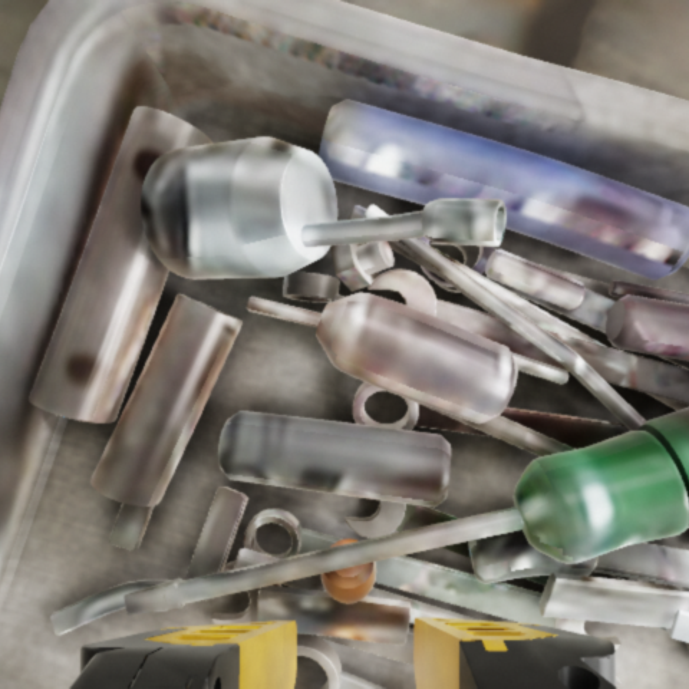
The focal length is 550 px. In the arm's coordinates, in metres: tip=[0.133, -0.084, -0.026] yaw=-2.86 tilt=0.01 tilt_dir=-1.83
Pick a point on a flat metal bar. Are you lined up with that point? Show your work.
Flat metal bar: at (582, 606)
Where the gripper would land: (357, 627)
Gap right in the picture ≈ 0.064 m
Gap up in the picture ≈ 0.008 m
Picture right, in the arm's axes = (cos(yaw), sin(yaw)) = (cos(-2.86), sin(-2.86)) = (-0.961, -0.278)
Picture up, in the arm's axes = (-sin(yaw), cos(yaw)) = (0.278, -0.961)
Move = gap right × picture right + gap up × picture up = 0.064 × (-0.961, -0.278) + 0.008 × (0.278, -0.961) = (-0.059, -0.025) m
New position = tip + move = (0.133, -0.084) + (-0.059, -0.025) = (0.074, -0.109) m
Length of the move = √((-0.059)² + (-0.025)²) = 0.064 m
Lined up (within 0.02 m)? 0.064 ≥ 0.02, so no
